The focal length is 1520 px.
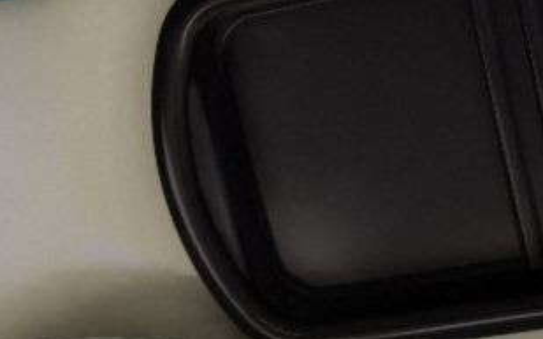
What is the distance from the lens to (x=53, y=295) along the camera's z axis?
64.6 centimetres

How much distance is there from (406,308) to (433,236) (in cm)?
3.1

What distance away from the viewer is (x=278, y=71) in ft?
1.933

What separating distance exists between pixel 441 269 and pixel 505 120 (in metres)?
0.066

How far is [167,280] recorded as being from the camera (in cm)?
62.9

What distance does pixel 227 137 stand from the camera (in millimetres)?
593

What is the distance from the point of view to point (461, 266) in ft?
1.945

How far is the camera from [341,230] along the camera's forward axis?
0.601m

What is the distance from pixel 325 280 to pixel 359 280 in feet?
0.045

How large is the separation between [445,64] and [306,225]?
0.285ft

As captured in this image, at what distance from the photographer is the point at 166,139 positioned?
57.8 centimetres

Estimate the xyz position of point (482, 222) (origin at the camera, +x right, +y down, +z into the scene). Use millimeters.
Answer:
(81, 20, 585)

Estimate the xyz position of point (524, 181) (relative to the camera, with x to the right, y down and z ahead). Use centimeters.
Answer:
(9.5, 0.5, 57.4)

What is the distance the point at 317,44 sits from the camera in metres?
0.582

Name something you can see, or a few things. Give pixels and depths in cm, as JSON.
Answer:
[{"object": "black tray", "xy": [464, 162], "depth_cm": 58.0}]
